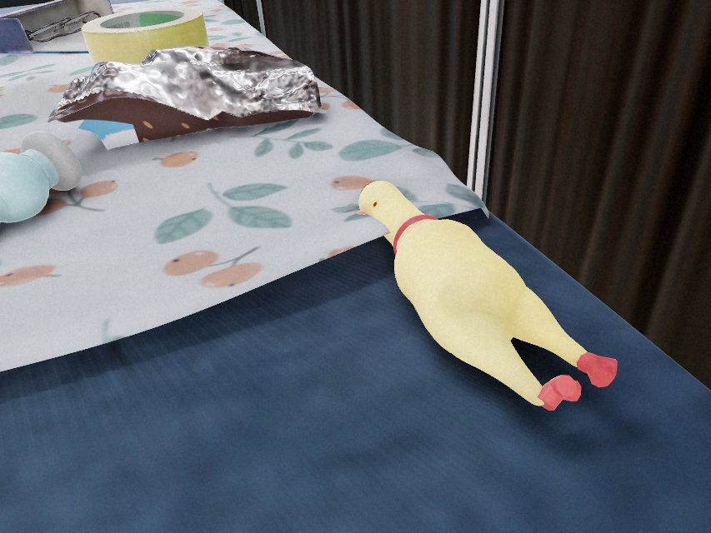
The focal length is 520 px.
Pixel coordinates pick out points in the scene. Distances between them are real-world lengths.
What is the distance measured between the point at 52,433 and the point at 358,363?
98mm

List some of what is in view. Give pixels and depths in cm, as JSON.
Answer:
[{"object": "brown snack bag", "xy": [167, 94], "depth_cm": 33.8}, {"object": "eyeglasses", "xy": [66, 28], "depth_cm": 66.9}, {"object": "yellow rubber chicken", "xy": [460, 320], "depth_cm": 16.4}]

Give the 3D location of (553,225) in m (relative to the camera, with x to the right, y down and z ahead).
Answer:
(0.225, -0.047, 0.591)

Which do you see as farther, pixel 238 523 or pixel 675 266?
pixel 675 266

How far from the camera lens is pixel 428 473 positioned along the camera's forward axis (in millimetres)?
145

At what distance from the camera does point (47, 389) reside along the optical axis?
18.1cm

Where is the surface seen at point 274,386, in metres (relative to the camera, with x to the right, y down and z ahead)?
(-0.027, 0.040, 0.175)

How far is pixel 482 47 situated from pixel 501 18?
0.06 meters

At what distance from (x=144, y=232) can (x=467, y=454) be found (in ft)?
0.61

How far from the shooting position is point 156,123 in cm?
34.9

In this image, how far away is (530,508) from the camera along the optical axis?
13.5 cm

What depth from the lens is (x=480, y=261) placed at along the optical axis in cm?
17.0

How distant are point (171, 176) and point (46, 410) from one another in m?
0.17

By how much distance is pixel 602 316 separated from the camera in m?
0.19

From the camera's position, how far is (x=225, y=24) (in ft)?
2.19

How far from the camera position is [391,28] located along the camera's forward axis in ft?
2.42

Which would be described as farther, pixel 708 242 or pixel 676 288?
pixel 676 288
